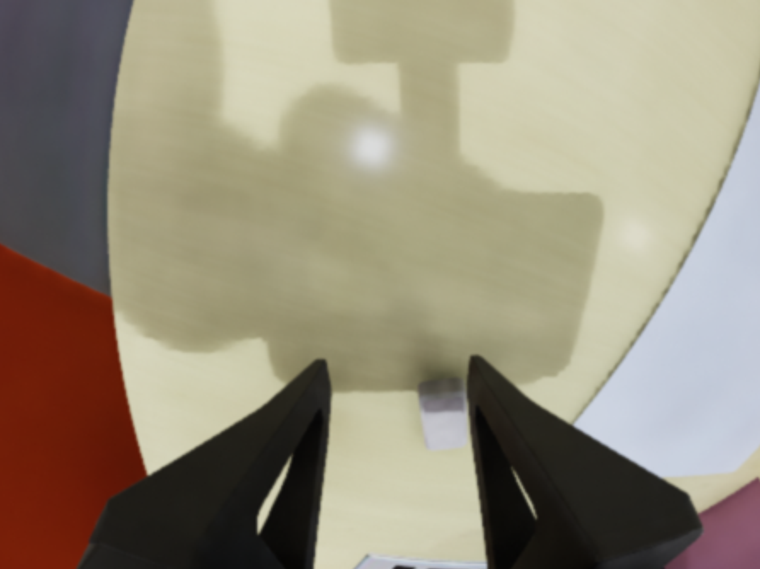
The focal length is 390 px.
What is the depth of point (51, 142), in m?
0.351
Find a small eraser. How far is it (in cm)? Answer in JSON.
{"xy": [438, 428], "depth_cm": 13.6}
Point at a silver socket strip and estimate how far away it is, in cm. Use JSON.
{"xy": [379, 563], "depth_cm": 23.1}
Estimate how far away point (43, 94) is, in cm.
31.8
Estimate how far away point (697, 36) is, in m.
0.074
